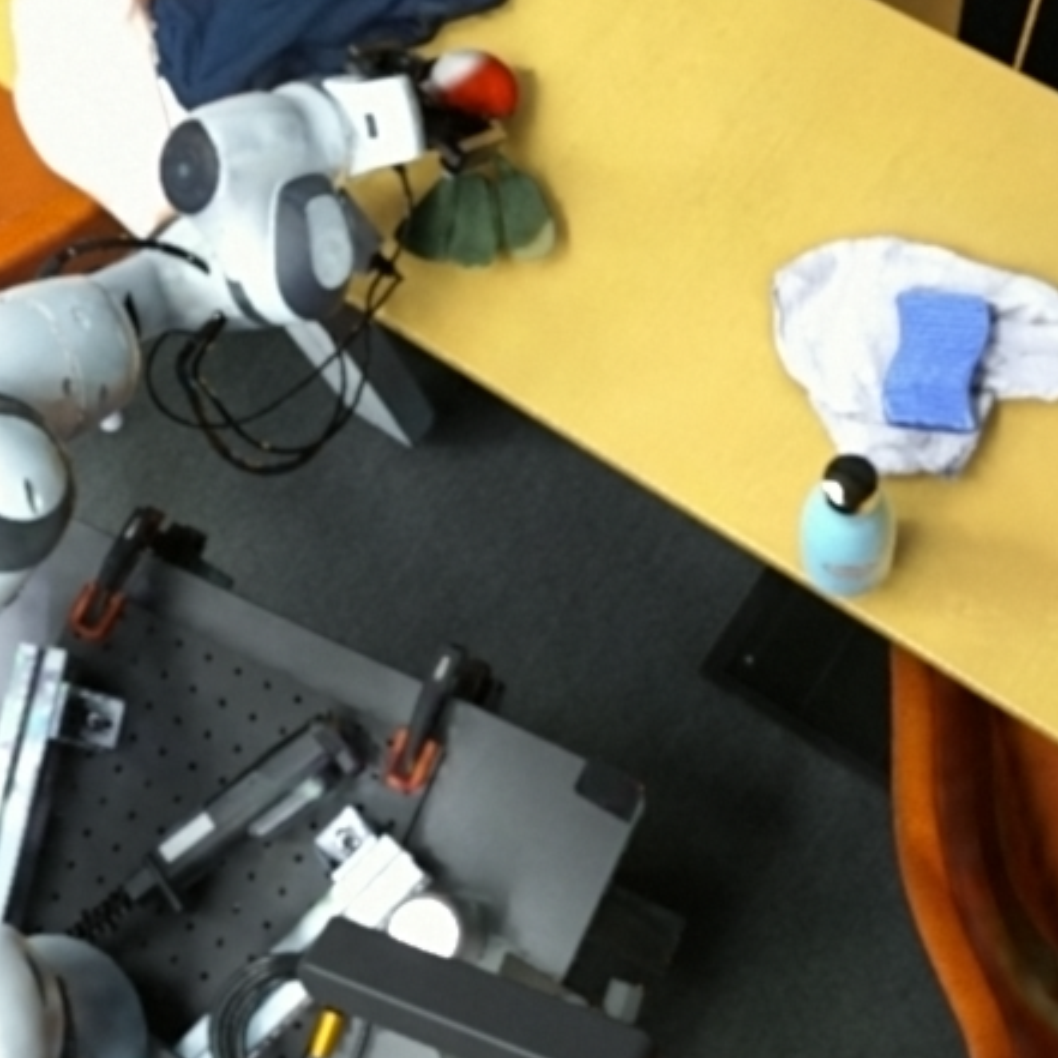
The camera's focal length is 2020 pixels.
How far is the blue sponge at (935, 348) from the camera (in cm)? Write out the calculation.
Physical span ≈ 11.2 cm
Opposite edges: (924, 431), (944, 292)
Span in the image = √((944 − 924)² + (431 − 292)²) = 140 px
Depth = focal length × physical span ÷ span in the image = 2020 × 11.2 ÷ 140 = 161.6 cm
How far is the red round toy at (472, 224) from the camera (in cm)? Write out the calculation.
Physical span ≈ 12.3 cm
Opposite edges: (408, 253), (541, 195)
Span in the image = √((541 − 408)² + (253 − 195)²) = 145 px
Depth = focal length × physical span ÷ span in the image = 2020 × 12.3 ÷ 145 = 171.4 cm
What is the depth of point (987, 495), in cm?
158.6
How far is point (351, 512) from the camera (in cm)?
247.3
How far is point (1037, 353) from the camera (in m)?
1.586
